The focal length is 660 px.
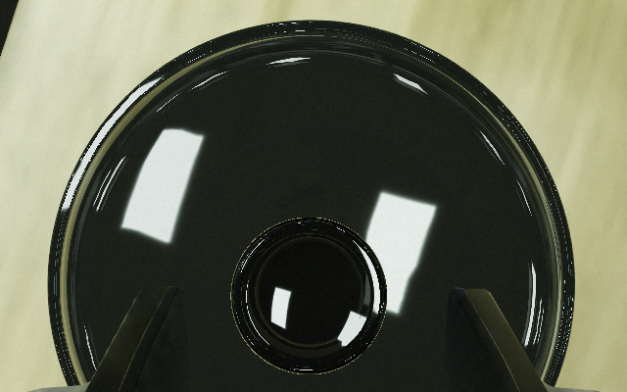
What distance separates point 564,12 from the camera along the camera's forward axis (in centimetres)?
23.9

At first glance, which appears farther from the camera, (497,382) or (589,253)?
(589,253)

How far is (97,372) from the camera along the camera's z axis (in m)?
0.086

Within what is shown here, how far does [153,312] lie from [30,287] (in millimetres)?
157

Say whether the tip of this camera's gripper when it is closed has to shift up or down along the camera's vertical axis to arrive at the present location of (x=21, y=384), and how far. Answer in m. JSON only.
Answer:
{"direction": "down", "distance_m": 0.044}

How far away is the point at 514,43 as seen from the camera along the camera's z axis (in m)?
0.239

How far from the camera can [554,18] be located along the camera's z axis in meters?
0.239

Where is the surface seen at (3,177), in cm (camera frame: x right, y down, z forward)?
(-11.2, -0.7, 23.8)

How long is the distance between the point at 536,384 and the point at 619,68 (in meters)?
0.189

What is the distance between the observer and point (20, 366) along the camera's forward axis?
23.7 centimetres

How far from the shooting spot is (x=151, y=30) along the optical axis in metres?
0.240

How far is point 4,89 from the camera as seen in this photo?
0.785ft

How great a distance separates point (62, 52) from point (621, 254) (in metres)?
0.215

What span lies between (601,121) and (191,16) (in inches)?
6.02

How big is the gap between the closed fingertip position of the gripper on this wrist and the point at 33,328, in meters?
0.158

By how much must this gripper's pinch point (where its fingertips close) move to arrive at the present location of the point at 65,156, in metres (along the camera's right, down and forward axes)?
(-0.090, -0.038, 0.121)

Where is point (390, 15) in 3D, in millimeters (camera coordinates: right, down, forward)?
(28, -66, 239)

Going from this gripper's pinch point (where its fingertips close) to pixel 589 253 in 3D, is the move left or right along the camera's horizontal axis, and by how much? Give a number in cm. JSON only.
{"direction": "right", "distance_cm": 9.9}

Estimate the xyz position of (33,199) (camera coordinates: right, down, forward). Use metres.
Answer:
(-0.101, 0.001, 0.238)

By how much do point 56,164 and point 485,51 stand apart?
6.32 inches

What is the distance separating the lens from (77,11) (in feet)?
0.787

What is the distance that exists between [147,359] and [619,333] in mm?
200

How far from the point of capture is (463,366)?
0.102 meters

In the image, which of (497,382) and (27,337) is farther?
(27,337)

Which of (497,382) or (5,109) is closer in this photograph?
(497,382)
